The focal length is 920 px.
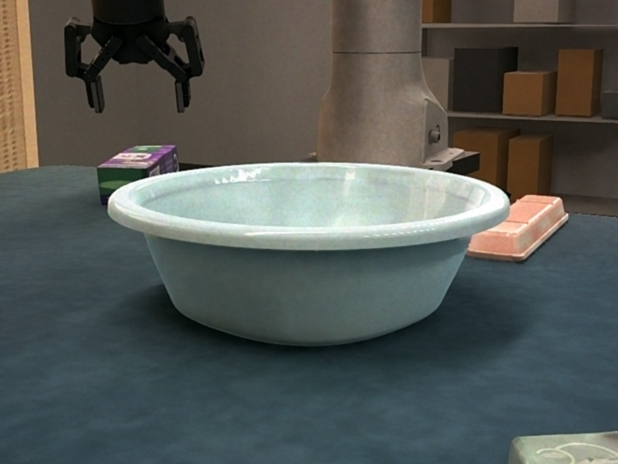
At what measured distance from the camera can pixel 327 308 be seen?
52.9 cm

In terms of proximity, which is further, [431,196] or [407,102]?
[407,102]

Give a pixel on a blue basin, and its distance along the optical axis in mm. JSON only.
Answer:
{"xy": [247, 246], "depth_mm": 492}

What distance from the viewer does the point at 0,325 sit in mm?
591

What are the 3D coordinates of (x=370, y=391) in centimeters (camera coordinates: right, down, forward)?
(3.2, 8.4, 48.4)

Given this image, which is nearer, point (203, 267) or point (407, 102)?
point (203, 267)

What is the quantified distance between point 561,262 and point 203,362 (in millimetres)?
350

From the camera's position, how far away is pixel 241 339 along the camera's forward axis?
56.5 centimetres

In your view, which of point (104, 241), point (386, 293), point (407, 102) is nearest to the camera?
point (386, 293)

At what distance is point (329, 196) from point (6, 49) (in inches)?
48.32

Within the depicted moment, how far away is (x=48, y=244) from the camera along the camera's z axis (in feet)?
2.661

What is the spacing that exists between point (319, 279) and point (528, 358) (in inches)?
5.13

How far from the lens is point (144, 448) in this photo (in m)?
0.420

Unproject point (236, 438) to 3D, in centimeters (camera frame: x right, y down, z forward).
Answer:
(-3.4, 9.6, 43.0)

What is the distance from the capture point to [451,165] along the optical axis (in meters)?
1.146

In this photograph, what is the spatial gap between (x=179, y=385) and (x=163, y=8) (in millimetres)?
573

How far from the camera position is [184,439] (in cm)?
42.9

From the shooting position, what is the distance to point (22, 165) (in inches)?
71.65
